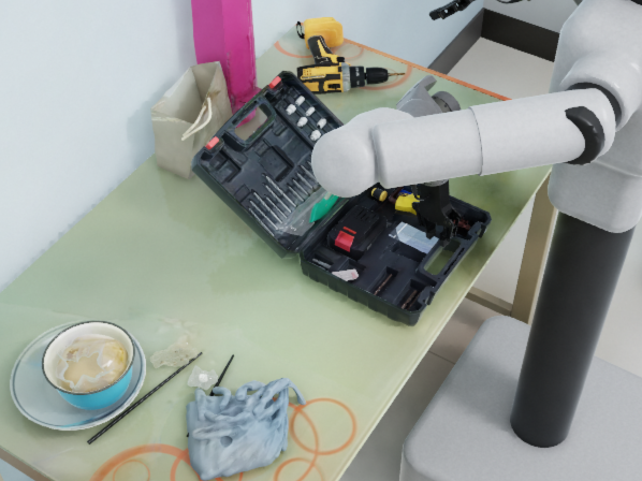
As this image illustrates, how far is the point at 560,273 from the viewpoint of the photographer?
1672 mm

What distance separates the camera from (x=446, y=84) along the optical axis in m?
2.10

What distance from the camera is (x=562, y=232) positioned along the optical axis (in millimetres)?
1623

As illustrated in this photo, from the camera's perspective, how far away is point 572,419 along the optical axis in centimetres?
201.2

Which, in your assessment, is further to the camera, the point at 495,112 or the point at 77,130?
the point at 77,130

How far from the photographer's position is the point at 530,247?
7.339ft

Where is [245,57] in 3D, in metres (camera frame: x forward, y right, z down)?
(1.902, -0.149, -0.360)

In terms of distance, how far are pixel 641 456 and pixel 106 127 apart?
128.5 cm

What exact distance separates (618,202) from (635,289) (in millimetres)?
1300

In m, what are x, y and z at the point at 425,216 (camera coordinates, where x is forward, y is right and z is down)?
(1.658, 0.180, -0.042)

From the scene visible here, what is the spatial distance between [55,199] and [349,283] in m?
0.58

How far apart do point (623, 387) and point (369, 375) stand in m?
0.82

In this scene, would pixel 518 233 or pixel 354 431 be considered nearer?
pixel 354 431

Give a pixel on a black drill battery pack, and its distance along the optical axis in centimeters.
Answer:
[363,220], 174.7 centimeters

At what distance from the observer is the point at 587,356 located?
182.4 cm

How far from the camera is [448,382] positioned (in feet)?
7.08

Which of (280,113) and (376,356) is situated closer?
(376,356)

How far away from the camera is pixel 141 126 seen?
1946 mm
